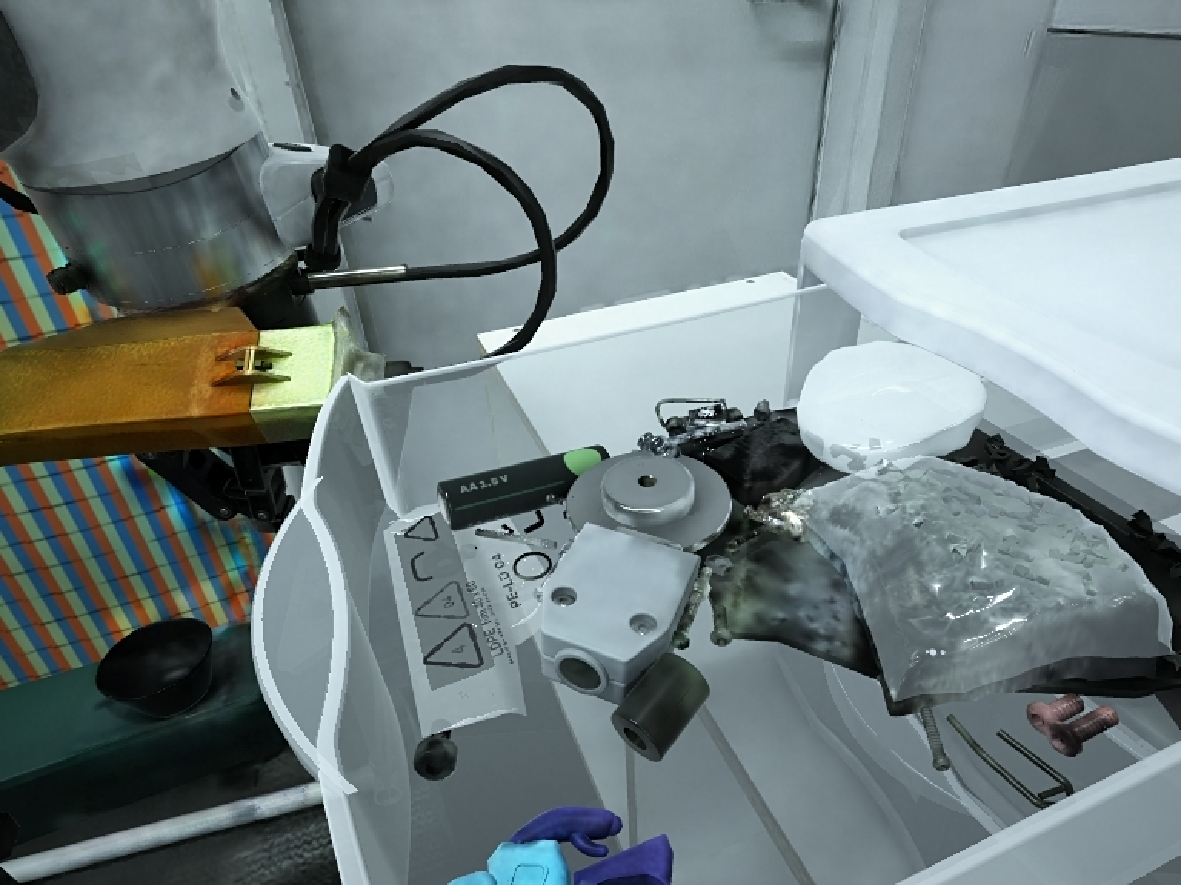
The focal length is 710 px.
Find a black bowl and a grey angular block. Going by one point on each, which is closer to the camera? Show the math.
Black bowl: at (136, 679), depth ≈ 103.7 cm
Grey angular block: at (642, 598), depth ≈ 14.9 cm
Compare the depths: 14.9 < 103.7
Answer: grey angular block
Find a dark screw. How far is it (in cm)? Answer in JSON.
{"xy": [431, 759], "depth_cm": 13.5}
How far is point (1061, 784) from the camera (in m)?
0.127
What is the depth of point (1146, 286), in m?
0.174
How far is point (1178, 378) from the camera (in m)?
0.132
